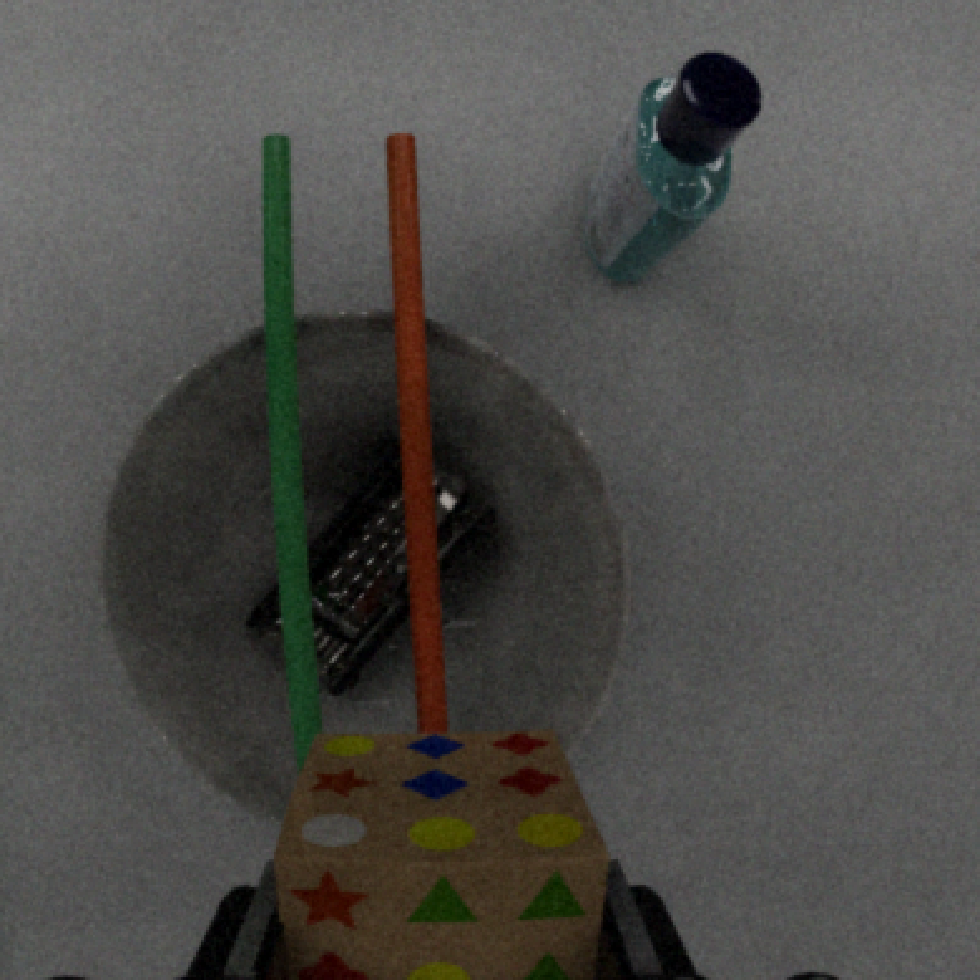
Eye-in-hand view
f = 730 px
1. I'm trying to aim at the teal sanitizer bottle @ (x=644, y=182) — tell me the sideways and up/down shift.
right: 60 mm, up: 165 mm
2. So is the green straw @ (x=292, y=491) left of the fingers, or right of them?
left
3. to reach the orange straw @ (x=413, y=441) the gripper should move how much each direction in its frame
left: 6 mm, up: 91 mm, forward: 58 mm
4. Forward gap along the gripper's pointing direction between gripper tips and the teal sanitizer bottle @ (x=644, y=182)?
69 mm
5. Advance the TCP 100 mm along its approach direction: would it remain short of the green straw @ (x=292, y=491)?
no
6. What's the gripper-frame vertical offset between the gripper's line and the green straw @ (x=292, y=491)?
up: 78 mm
